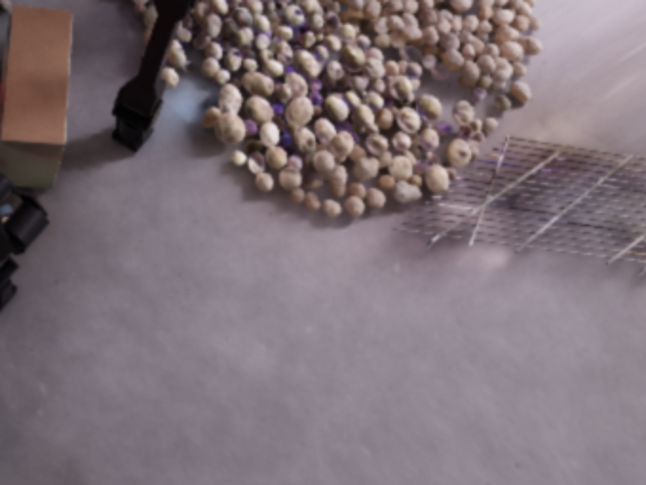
### What's the z-distance of pixel 588,143 from the camera (centimeters)? Just the number.
268

### camera to pixel 50,343 longer than camera to pixel 574,179? Yes or no?
No

### What distance is the closed cardboard carton @ 44,56 from the camera at (centimeters)? Just the number.
223

### Measure how far the closed cardboard carton @ 44,56 and pixel 574,179 are from each other. In centimeters, please. Just the number.
124

### How distant is pixel 217,19 from pixel 532,155 (centimeters)? Just the number.
79

### Distance of pixel 532,155 from the lens (centimeters)? Just the number.
258

